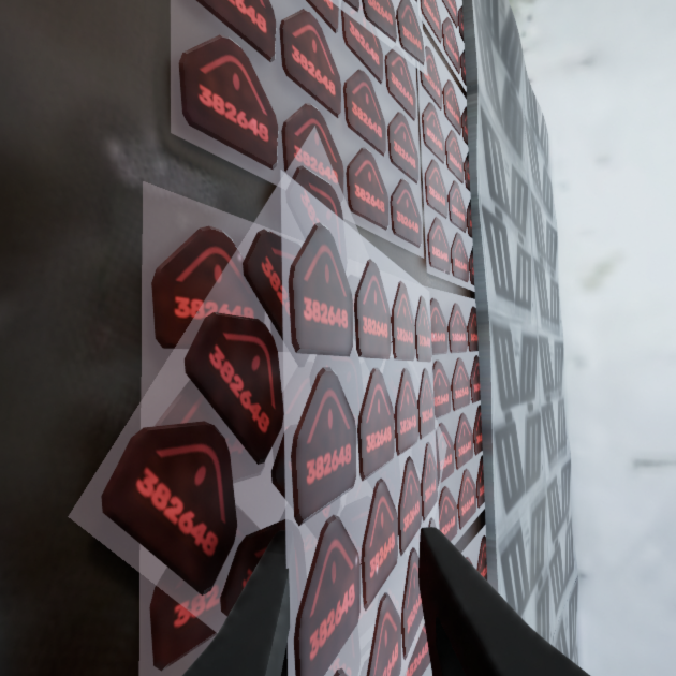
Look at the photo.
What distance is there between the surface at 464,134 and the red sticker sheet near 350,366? The distance is about 25.6 cm.
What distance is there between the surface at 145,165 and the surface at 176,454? The distance is about 5.6 cm.
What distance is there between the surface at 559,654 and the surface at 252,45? The distance is about 13.8 cm.
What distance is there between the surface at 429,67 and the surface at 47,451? The distance is about 26.4 cm.
